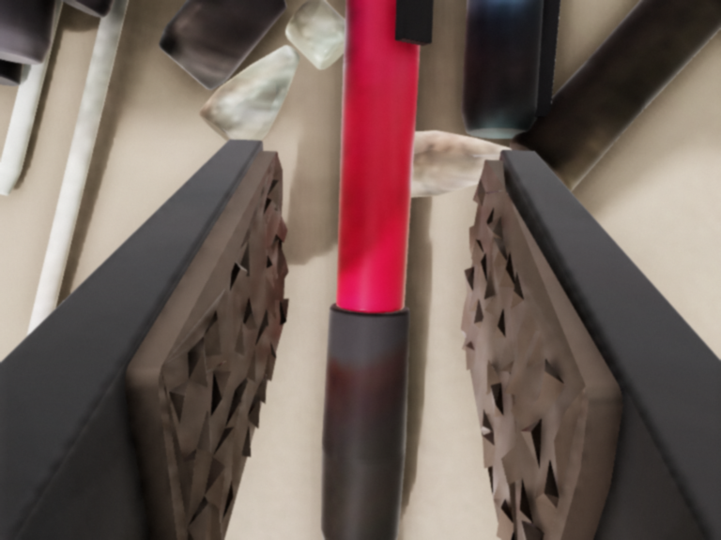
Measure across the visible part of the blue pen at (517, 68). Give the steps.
Physical size ≈ 1.2 cm
Edge pixels: (463, 66), (554, 71)
Size in pixels = √((554 - 463)² + (71 - 66)²) = 91 px
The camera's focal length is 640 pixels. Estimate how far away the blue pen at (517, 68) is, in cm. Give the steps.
Depth = focal length × physical size / size in pixels = 640 × 1.2 / 91 = 8.4 cm
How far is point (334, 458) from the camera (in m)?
0.087
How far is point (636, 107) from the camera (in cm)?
8.7
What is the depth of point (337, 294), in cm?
8.8
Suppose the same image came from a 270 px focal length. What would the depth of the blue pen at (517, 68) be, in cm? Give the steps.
Depth = focal length × physical size / size in pixels = 270 × 1.2 / 91 = 3.6 cm
